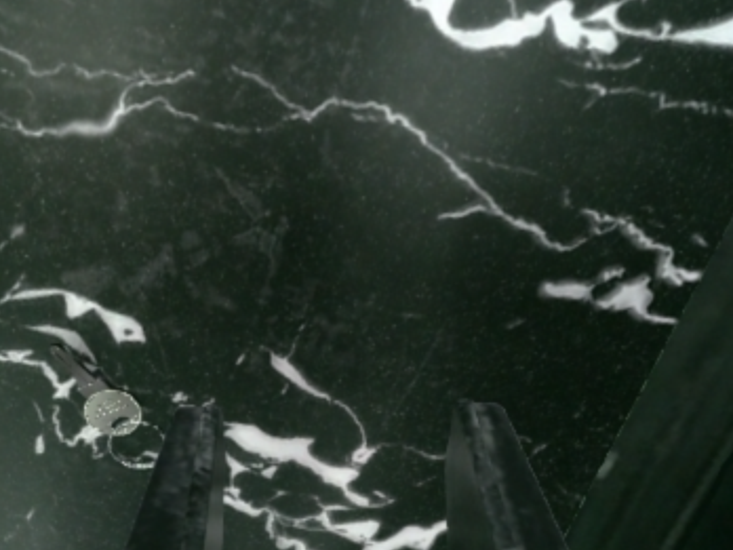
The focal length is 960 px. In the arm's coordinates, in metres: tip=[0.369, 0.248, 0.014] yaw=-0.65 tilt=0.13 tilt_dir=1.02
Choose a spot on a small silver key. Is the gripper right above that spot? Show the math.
Small silver key: at (95, 414)
Spot straight below the gripper: (317, 201)
Error right in the picture ≈ -0.057 m
Error up in the picture ≈ -0.059 m
Picture right, in the arm's axes = (cos(yaw), sin(yaw)) = (cos(-0.65), sin(-0.65)) = (0.796, -0.605)
Picture up, in the arm's axes = (-sin(yaw), cos(yaw)) = (0.605, 0.796)
Move = error right × picture right + error up × picture up = -0.057 × (0.796, -0.605) + (-0.059) × (0.605, 0.796) = (-0.081, -0.012) m
Target = tip + move = (0.369, 0.248) + (-0.081, -0.012) = (0.288, 0.236) m
Distance to move = √((-0.081)² + (-0.012)²) = 0.082 m
Lined up (within 0.02 m)? 0.082 ≥ 0.02, so no
